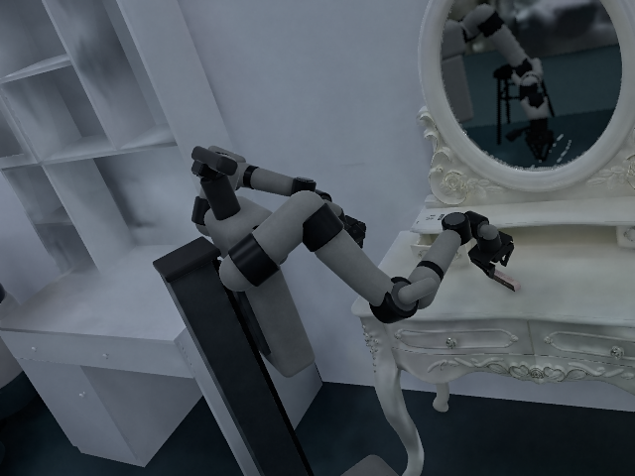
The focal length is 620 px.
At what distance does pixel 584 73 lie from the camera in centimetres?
160.2

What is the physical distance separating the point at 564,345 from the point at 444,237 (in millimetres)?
456

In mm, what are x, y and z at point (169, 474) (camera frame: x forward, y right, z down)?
(2550, -608, 970)

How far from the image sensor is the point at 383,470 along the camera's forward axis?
198.6cm

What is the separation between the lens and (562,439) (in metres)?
2.11

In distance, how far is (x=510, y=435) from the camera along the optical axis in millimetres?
2192

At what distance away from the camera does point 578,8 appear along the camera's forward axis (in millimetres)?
1529

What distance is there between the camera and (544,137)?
5.694 feet

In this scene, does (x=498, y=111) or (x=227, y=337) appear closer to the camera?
(x=227, y=337)

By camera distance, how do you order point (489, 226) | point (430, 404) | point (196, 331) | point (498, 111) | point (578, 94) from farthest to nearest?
point (430, 404) > point (498, 111) > point (578, 94) > point (489, 226) > point (196, 331)

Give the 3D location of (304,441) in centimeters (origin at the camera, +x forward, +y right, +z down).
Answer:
(247.6, -5.3, 81.2)

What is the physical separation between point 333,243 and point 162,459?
183.6 centimetres

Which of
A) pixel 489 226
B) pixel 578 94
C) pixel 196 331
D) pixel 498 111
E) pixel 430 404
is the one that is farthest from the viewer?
pixel 430 404

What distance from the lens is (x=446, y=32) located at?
170.0 cm

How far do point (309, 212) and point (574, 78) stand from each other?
0.88m

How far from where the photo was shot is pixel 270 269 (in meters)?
1.22

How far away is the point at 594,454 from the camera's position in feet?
6.64

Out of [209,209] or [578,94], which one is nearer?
[209,209]

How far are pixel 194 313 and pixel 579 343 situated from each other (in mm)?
940

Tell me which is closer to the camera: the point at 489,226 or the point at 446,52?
the point at 489,226

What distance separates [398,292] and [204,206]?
0.51 m

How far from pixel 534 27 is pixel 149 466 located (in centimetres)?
222.4

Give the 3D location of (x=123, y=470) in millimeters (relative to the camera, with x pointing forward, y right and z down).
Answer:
(2657, -829, 994)
